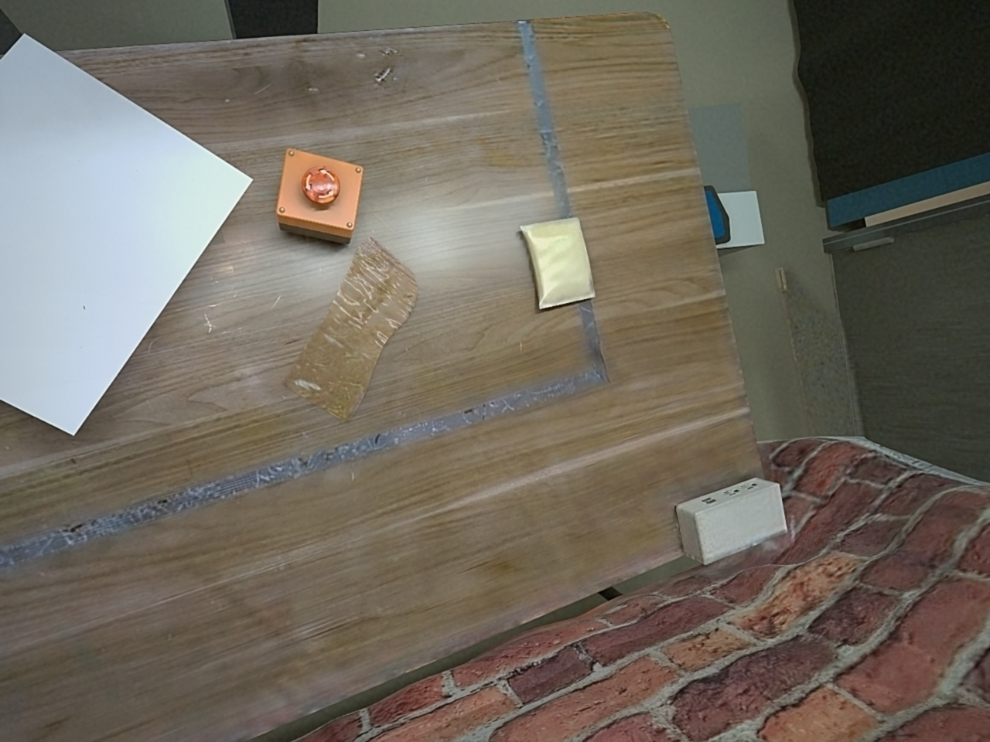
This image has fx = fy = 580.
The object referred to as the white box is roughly 0.146 m long.
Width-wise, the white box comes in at 0.082 m.
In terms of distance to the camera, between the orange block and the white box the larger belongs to the white box.
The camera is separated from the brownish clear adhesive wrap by 0.664 m.
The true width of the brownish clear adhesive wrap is 0.073 m.
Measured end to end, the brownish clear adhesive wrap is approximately 0.191 m.
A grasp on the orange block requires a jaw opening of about 0.077 m.
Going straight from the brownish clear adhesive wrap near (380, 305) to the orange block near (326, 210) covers 0.123 m.
